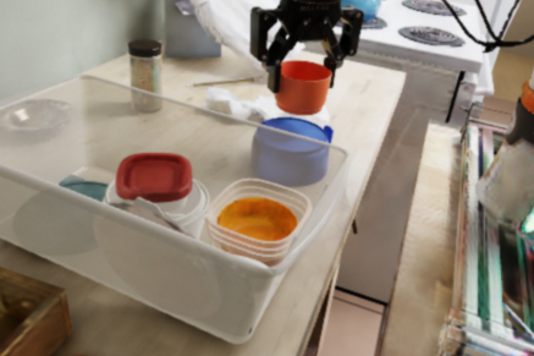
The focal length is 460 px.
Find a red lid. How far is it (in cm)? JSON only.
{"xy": [144, 181], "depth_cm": 40.7}
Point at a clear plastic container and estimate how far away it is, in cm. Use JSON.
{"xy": [89, 110], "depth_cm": 54.7}
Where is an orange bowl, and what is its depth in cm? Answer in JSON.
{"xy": [309, 94], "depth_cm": 56.5}
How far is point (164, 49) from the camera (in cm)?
97.6
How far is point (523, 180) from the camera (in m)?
0.541
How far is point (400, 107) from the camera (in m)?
1.266
